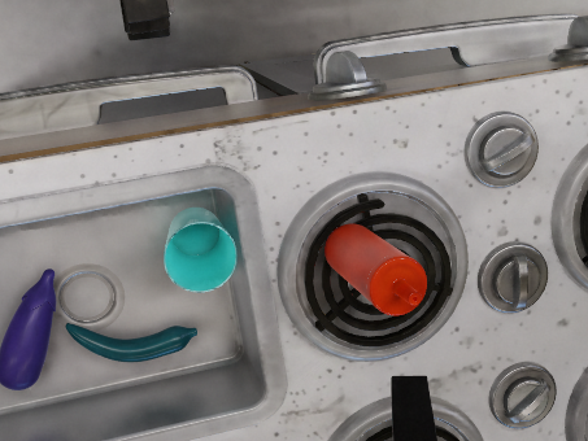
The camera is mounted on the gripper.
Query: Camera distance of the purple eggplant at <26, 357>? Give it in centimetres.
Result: 56.6
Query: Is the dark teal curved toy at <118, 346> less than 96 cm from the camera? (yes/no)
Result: Yes
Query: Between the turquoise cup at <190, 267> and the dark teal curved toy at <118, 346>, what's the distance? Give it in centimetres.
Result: 8.1
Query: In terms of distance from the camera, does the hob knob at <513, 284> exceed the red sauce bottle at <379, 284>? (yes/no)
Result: Yes
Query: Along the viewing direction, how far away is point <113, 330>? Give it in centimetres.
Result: 60.3
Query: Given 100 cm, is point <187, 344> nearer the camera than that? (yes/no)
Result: Yes
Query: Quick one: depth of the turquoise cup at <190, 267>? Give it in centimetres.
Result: 57.3
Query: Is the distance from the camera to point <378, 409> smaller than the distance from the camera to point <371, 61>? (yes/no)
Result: Yes
